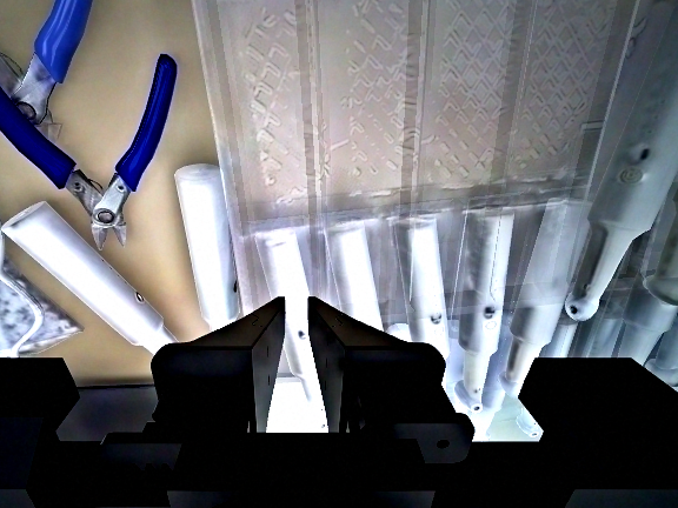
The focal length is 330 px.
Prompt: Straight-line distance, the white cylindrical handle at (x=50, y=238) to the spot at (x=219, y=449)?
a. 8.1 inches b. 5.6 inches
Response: a.

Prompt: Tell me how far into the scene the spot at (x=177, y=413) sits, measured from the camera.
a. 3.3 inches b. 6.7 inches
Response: a.

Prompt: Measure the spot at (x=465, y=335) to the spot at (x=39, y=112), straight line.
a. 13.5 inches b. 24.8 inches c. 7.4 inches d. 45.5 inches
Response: a.

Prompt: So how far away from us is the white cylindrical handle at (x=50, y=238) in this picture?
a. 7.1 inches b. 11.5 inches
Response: a.

